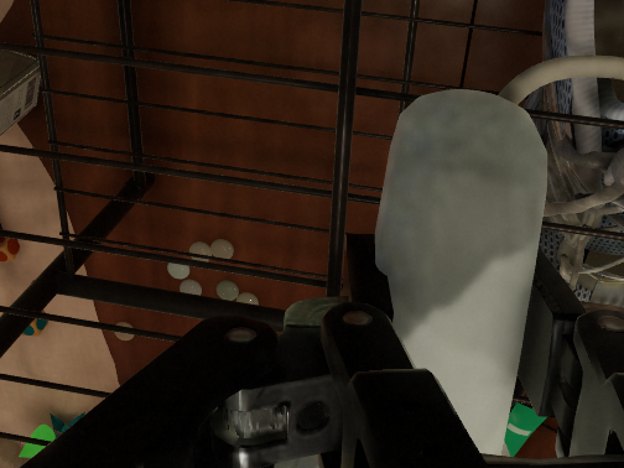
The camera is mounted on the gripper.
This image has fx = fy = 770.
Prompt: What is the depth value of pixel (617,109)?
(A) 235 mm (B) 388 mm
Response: A

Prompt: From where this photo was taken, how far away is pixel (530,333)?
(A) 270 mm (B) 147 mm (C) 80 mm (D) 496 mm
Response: B

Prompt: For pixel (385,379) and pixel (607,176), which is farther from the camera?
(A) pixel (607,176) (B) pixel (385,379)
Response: A

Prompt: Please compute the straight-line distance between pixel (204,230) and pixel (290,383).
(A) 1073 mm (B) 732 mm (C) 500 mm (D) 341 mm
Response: C

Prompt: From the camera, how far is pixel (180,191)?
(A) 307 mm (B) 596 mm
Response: B

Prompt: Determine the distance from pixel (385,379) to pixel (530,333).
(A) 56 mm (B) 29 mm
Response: A

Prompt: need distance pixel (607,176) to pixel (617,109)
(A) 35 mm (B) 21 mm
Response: B

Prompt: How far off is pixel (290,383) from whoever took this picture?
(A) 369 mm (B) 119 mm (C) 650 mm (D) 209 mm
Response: B

